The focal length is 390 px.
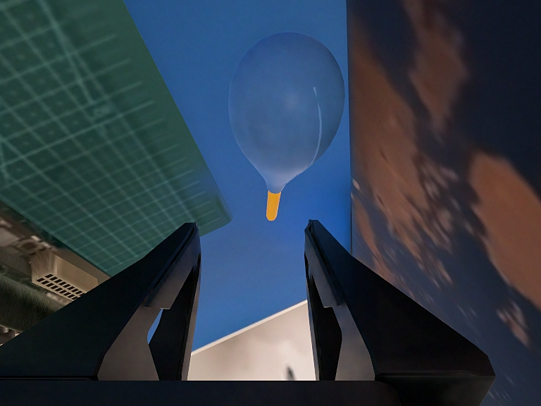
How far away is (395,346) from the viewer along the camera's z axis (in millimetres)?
69

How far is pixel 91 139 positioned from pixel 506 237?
0.505 feet

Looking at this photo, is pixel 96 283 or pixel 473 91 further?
pixel 96 283

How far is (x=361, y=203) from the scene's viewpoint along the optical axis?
0.25m

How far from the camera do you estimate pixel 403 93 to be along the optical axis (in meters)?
0.14

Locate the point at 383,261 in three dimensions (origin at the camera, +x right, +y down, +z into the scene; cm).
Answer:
(7.5, 3.9, 25.6)

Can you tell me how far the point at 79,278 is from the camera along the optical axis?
0.660 ft

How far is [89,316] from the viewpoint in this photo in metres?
0.08

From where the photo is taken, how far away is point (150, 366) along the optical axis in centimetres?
9.2

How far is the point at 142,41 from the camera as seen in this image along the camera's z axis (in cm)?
13.5

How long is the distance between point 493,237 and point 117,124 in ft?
0.47

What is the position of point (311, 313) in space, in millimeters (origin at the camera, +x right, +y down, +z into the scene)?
(13, 36, 127)

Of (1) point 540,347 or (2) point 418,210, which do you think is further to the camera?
(2) point 418,210

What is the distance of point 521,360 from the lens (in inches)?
5.32

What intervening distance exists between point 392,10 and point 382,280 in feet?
0.29

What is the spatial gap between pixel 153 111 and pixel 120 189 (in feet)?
0.15

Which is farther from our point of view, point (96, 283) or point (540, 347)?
point (96, 283)
